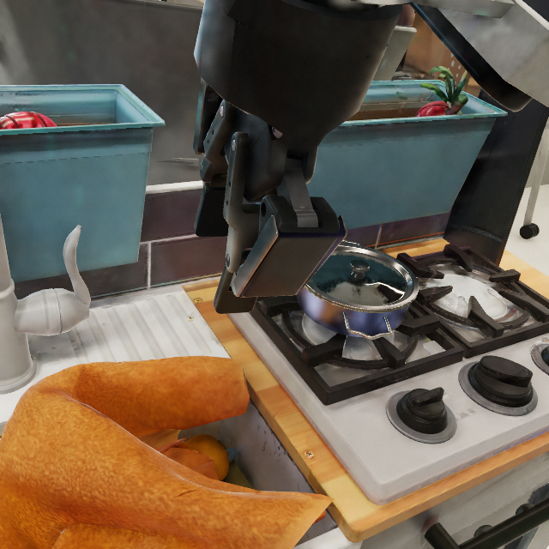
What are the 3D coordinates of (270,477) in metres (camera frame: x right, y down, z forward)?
(-0.003, 0.152, 0.436)

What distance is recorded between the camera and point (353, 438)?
0.39 meters

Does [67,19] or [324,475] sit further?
[67,19]

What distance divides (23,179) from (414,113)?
41.6cm

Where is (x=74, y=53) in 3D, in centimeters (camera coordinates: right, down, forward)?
(-18.2, -20.1, 52.9)

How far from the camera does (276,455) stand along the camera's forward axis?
0.42 m

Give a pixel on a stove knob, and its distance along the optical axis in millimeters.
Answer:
[497, 389], 432 millimeters

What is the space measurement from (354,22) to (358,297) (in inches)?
10.51

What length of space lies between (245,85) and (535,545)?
1.997 feet

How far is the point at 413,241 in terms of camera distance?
68.0 centimetres

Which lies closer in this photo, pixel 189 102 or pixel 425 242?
pixel 189 102

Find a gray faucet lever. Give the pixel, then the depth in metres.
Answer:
[55,316], 0.397 metres

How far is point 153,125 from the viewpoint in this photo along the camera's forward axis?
40.2 centimetres

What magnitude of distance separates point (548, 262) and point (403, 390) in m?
1.76

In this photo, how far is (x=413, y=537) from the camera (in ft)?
1.41

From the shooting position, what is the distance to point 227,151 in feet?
0.94

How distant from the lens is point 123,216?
440mm

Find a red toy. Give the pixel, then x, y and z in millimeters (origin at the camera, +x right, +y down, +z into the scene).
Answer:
(442, 107), at (165, -164, 572)

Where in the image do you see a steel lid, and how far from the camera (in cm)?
[354, 273], 46.4 cm

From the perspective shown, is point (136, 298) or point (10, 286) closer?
point (10, 286)

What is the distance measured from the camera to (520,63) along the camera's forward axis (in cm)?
20.7
